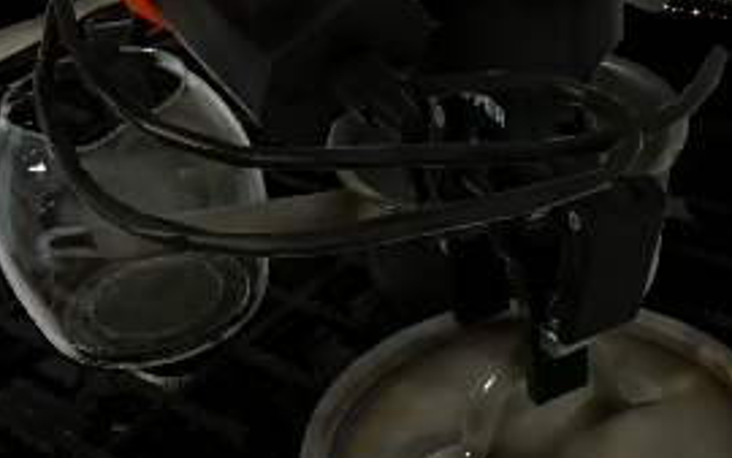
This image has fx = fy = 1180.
[INFO] camera-to-pixel (538, 340) distance: 396 millimeters
[INFO] pixel (557, 247) / pixel (383, 98) distance: 162 millimeters
[INFO] spatial distance pixel (538, 340) to pixel (497, 90): 158 millimeters
[INFO] pixel (361, 348) or pixel (638, 394) in front: pixel (638, 394)
[INFO] pixel (722, 448) to pixel (638, 394) dist: 40 millimeters
